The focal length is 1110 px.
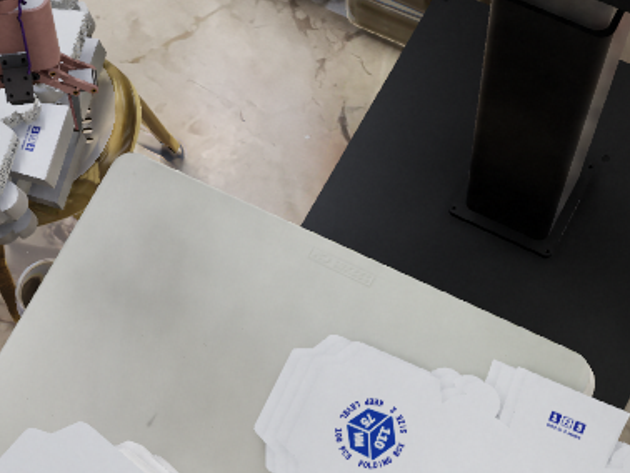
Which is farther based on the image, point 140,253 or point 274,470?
point 140,253

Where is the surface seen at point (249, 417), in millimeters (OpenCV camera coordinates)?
(-72, 199, 1208)

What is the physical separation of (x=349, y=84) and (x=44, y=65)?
114.2 cm

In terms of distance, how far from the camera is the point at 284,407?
47.44 inches

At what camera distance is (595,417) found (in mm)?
1169

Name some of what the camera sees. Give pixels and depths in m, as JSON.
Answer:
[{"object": "white cardboard blank", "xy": [272, 407], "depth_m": 1.209}]

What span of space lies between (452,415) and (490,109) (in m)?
0.440

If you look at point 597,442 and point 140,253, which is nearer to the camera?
point 597,442

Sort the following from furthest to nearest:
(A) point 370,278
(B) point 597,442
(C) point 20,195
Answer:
(C) point 20,195 → (A) point 370,278 → (B) point 597,442

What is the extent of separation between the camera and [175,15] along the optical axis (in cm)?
229.3

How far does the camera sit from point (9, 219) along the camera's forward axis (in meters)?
1.603

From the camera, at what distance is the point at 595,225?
171.9 centimetres

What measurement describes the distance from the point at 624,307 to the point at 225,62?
977 millimetres

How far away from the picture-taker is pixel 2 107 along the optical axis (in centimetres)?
156.9

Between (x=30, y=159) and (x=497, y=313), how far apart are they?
2.362 ft

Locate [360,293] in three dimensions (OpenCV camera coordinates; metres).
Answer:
(0.052, 0.065, 1.253)

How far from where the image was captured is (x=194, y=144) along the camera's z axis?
2.179 meters

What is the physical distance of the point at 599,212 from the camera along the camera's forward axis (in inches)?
67.98
